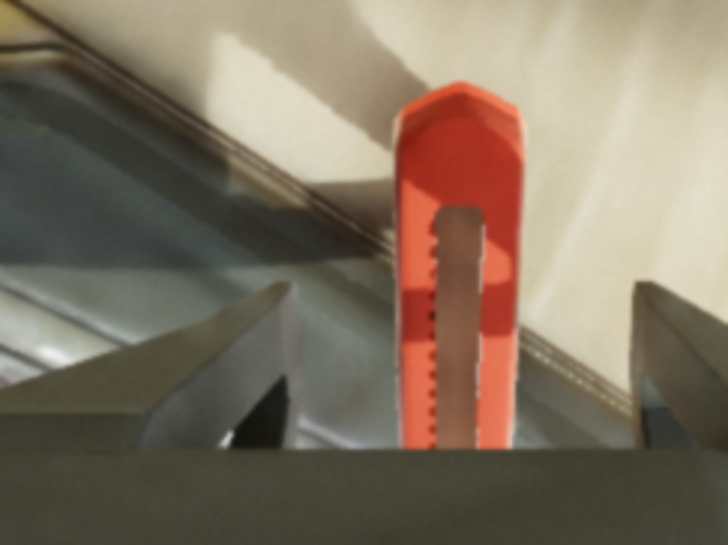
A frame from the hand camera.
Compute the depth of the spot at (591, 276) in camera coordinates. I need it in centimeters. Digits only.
23.4

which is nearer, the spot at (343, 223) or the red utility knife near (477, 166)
red utility knife near (477, 166)

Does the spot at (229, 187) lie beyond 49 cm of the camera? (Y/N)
N

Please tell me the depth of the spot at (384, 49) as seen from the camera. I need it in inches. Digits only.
8.1

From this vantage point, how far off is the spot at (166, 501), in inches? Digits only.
4.9

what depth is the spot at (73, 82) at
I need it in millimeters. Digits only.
208

